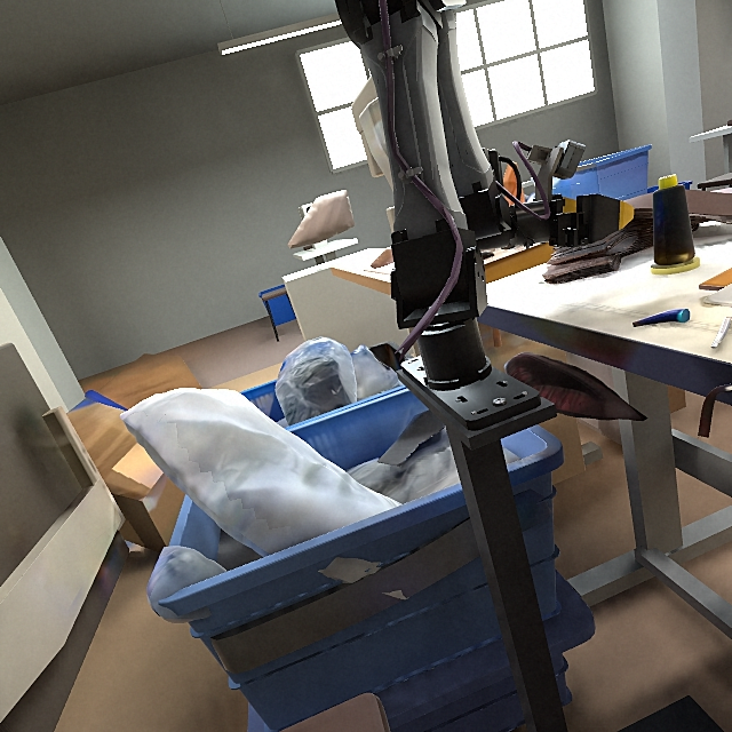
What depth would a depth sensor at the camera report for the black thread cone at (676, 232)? 63.0cm
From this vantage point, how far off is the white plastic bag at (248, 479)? 64.2cm
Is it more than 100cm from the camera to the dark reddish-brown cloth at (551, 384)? no
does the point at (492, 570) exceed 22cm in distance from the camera yes
